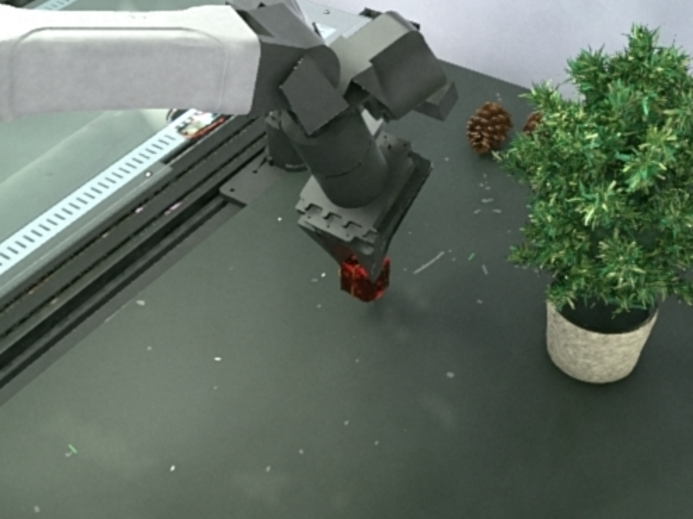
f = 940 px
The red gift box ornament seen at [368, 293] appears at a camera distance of 85.7 centimetres.
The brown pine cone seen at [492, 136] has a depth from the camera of 105.5 centimetres.
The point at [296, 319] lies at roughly 89.5 centimetres from the camera.
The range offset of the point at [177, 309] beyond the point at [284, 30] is 27.0 centimetres.
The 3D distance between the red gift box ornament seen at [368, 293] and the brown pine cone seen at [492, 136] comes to 29.5 centimetres.
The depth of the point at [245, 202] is 103.2 centimetres.
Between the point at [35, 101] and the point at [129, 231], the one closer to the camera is the point at [35, 101].
